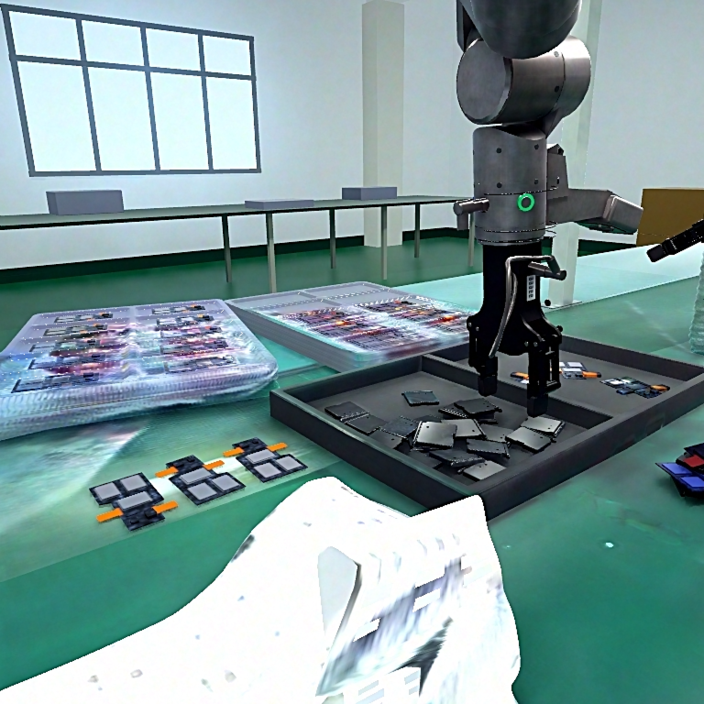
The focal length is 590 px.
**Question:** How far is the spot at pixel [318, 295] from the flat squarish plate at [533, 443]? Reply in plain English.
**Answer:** Close to 73.7 centimeters.

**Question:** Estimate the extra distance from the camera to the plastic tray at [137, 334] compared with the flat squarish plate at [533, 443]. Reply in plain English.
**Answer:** 31.9 centimeters behind.

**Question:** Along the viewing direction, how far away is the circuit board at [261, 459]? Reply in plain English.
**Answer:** About 60.7 centimeters.

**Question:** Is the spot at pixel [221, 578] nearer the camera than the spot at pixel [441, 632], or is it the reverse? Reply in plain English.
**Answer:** Should be the spot at pixel [441, 632].

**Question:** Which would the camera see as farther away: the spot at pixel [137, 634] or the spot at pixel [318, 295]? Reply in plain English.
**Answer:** That would be the spot at pixel [318, 295].

